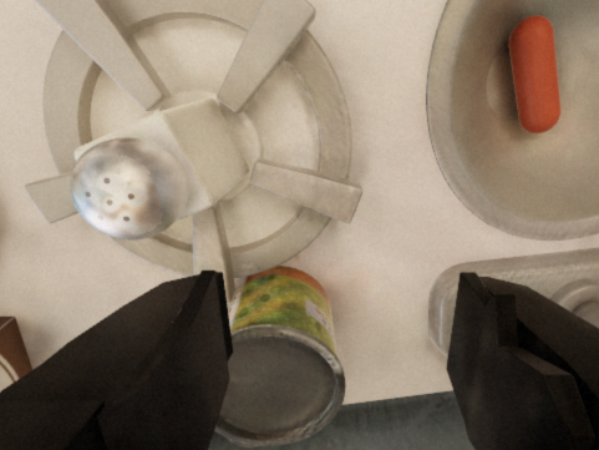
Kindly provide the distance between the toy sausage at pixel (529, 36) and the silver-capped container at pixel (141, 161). 204 mm
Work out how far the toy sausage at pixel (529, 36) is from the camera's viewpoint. 183 mm
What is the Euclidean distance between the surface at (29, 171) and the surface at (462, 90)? 228 mm
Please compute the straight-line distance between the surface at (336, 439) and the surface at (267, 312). 114 mm
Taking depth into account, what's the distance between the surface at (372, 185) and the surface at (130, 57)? 112 mm
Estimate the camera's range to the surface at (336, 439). 206 mm
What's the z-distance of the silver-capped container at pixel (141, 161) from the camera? 89 mm
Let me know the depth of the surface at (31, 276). 196 mm
